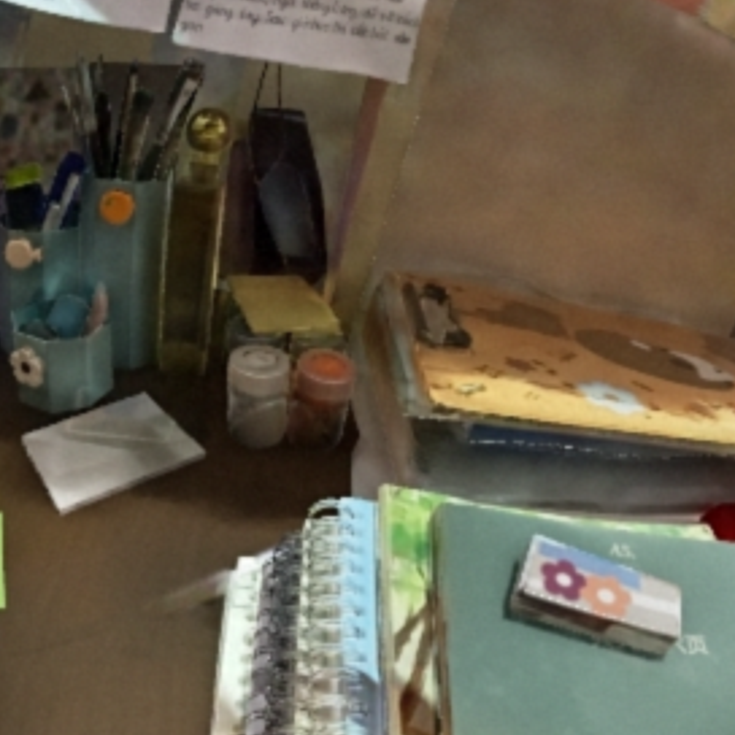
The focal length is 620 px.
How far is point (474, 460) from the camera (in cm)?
28.7
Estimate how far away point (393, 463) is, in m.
0.32
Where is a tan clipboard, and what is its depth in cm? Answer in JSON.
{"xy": [630, 385], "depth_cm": 32.6}
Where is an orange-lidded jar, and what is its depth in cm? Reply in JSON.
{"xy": [303, 428], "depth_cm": 31.5}
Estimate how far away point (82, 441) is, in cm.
26.8
